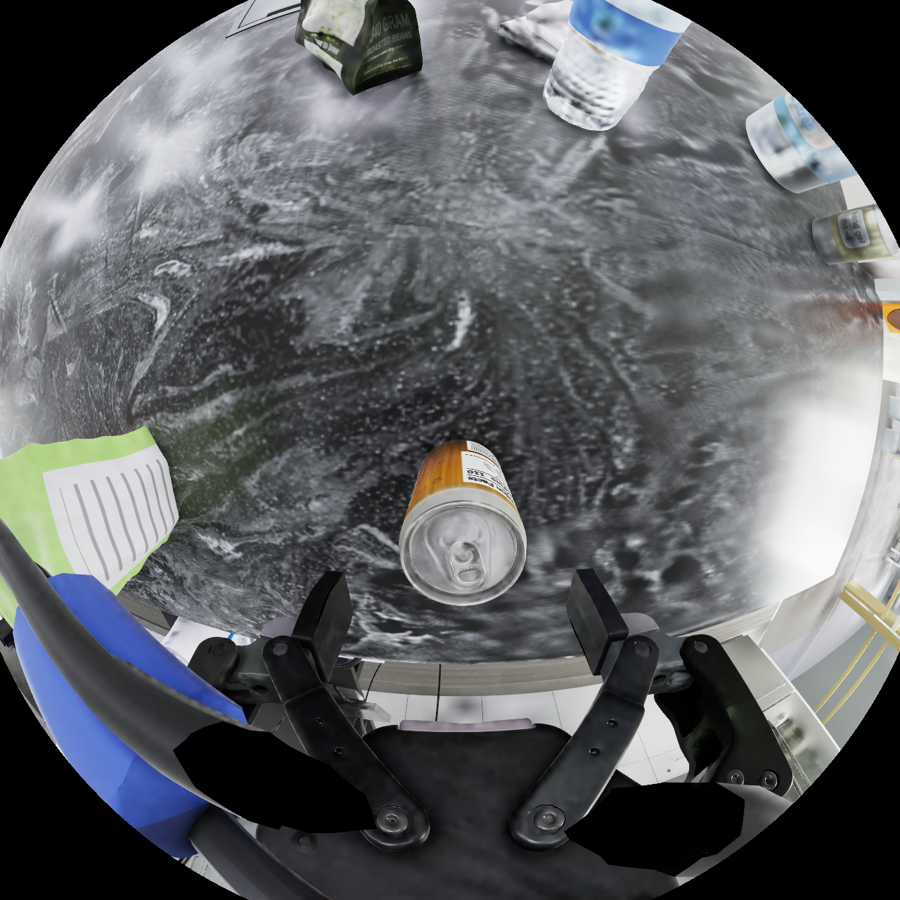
How much distance separates the camera from the small brown can? [cm]
13.9 centimeters

Nearer to the end effector: the point at (471, 519) or the point at (143, 503)?
the point at (471, 519)

how far sideways is the small brown can from the tool tip
[cm]
0.7 centimeters to the right

is the point at (125, 443) more right than the gripper fingers
nope

How far does the arm still need to advance before the fingertips are even with the point at (125, 443)? [cm]
7.8 centimeters

Based on the hand-eye camera, up or down to aim at the small brown can?
up

